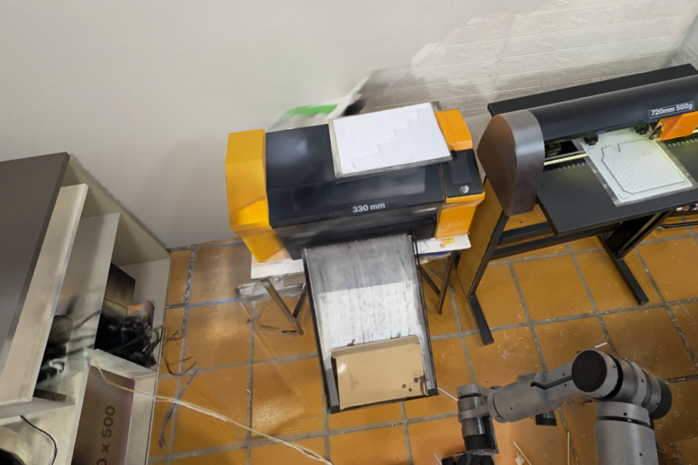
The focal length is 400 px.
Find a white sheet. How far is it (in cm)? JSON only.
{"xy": [611, 187], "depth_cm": 107.9}
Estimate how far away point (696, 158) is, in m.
1.12
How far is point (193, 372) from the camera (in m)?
1.77
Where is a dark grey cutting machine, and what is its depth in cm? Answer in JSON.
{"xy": [522, 130], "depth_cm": 99.5}
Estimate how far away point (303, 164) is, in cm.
108.1
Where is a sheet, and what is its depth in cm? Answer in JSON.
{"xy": [369, 154], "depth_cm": 108.6}
